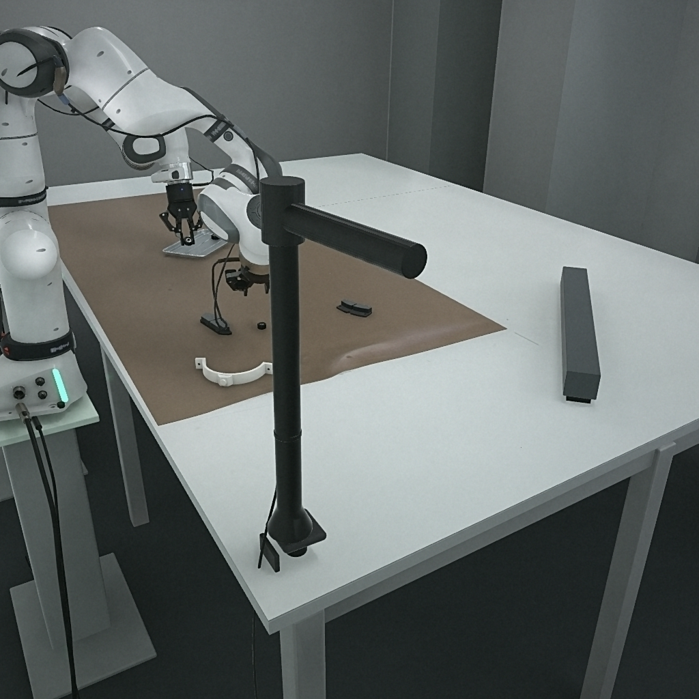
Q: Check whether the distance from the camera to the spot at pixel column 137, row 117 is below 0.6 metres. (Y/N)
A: N
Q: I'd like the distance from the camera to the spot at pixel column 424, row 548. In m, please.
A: 0.96 metres
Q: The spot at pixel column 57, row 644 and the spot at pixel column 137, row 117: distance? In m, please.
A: 1.23 metres
